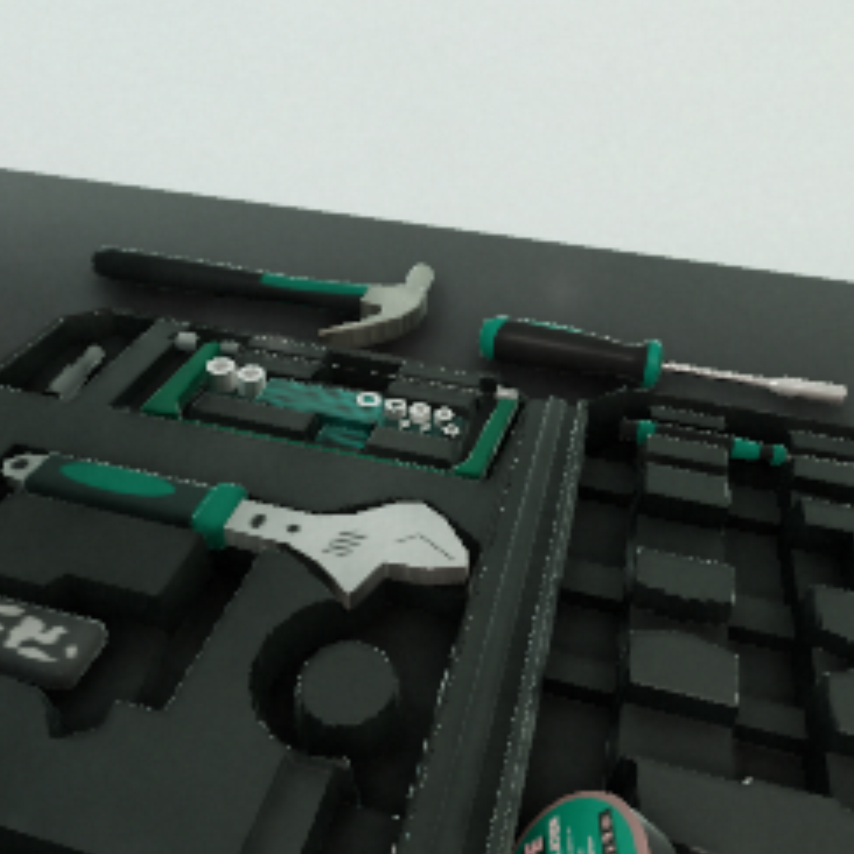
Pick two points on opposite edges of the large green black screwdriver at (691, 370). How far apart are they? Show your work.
Physical size ≈ 20.2 cm
Edges: (480, 336), (843, 395)
Apparent size = √((843 - 480)² + (395 - 336)²) = 368 px
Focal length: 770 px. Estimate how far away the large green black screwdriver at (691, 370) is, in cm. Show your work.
Depth = focal length × physical size / apparent size = 770 × 20.2 / 368 = 42.3 cm
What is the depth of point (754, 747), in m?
0.265
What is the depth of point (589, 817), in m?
0.210
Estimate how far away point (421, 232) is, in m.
0.602
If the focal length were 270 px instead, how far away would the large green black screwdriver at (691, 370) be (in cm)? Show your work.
Depth = focal length × physical size / apparent size = 270 × 20.2 / 368 = 14.8 cm
